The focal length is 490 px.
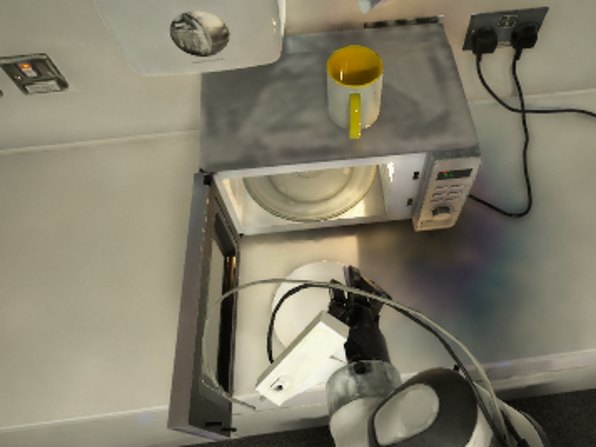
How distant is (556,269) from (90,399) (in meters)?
0.866

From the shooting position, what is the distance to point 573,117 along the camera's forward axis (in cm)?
104.0

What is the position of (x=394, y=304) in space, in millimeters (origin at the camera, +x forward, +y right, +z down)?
(403, 82, 68)

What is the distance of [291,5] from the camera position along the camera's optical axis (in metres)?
0.832

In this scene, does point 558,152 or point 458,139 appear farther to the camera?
point 558,152

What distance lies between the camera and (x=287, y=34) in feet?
2.901

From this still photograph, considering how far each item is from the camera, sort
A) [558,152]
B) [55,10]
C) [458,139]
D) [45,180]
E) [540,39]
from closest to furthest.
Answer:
[458,139] → [55,10] → [540,39] → [558,152] → [45,180]

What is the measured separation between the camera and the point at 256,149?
0.753 meters

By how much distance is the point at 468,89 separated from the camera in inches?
41.00

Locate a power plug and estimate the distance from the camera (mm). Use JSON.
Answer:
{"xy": [484, 40], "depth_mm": 889}

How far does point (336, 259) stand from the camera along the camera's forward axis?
93.4 cm

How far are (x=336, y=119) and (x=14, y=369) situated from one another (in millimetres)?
704

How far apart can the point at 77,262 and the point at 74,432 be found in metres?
0.347

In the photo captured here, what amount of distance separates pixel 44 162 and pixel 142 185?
0.230 metres

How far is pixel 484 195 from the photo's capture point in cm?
96.9

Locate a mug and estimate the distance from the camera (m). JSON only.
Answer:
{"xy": [363, 102], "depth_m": 0.701}

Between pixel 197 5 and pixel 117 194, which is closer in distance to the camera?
pixel 197 5

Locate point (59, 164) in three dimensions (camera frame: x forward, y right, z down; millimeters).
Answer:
(1093, -506, -126)

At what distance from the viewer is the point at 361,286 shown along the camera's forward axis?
62.2 cm
